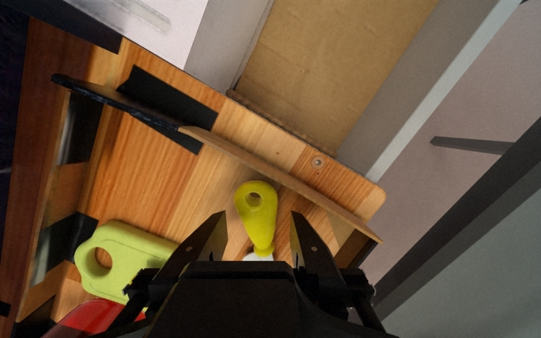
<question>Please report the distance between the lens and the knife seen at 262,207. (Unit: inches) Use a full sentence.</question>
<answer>The z-distance from the camera to the knife seen at 262,207 is 4.3 in.</answer>
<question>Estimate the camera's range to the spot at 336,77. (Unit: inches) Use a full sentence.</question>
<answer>Measured from the camera, the spot at 336,77 is 7.6 in away.</answer>
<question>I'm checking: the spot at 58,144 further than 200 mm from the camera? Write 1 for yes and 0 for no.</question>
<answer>0</answer>
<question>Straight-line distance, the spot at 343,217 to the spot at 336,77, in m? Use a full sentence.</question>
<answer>Taking depth into account, the spot at 343,217 and the spot at 336,77 are 0.173 m apart.</answer>
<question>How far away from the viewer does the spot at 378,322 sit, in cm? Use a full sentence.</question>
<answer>Seen from the camera, the spot at 378,322 lies at a depth of 5.5 cm.</answer>
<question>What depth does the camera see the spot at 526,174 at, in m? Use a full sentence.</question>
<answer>The spot at 526,174 is at a depth of 0.120 m.</answer>
